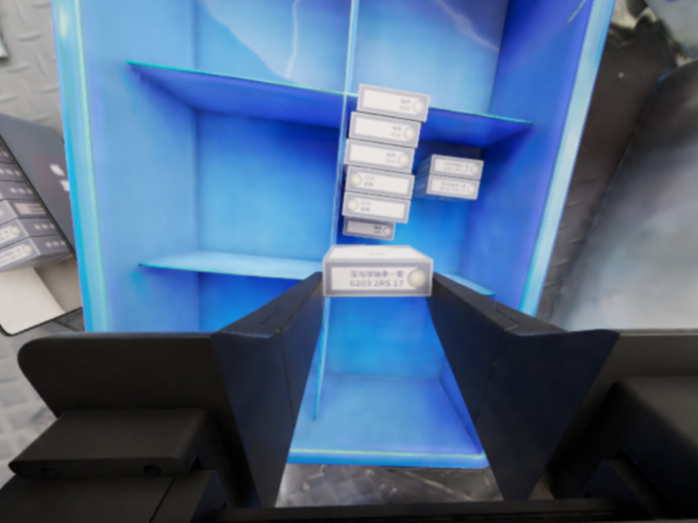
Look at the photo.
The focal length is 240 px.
How far back from the lens is the spot at (115, 214), in inches?
Answer:
Around 6.8 in
How far into the scene is the spot at (406, 357), counting from the camera, in inches?
Answer:
Around 11.3 in
Please report the distance between the lens and the small box at pixel (339, 275). I need it in inches.
Answer:
Around 3.9 in
Compare the depth of the spot at (495, 355) and the spot at (467, 192). Which is farther?
Answer:
The spot at (467, 192)
